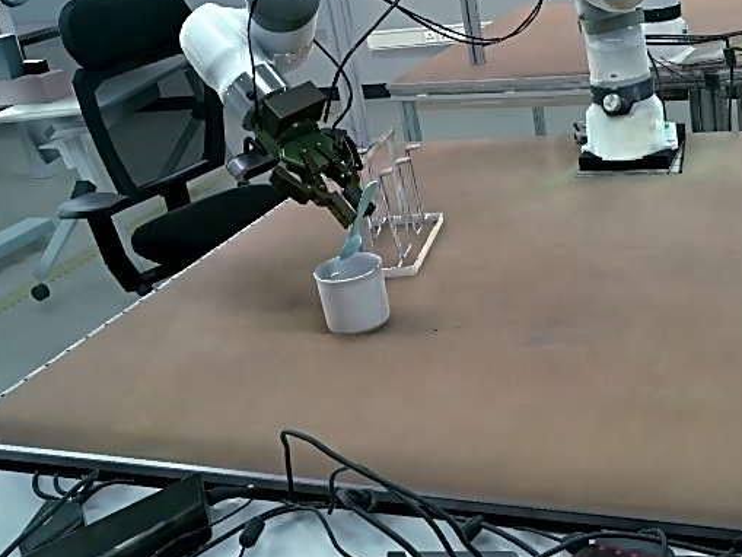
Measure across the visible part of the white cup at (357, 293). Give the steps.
True size ≈ 8.8 cm
Edge pixels: (322, 301), (386, 287)
Size in pixels = √((386 − 322)² + (301 − 287)²) = 66 px
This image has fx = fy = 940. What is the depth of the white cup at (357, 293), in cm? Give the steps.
Depth = focal length × true size ÷ size in pixels = 940 × 8.8 ÷ 66 = 125.3 cm
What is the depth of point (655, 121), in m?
1.747
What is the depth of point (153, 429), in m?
1.124
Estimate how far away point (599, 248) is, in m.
1.445
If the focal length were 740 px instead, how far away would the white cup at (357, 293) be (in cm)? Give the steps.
Depth = focal length × true size ÷ size in pixels = 740 × 8.8 ÷ 66 = 98.7 cm
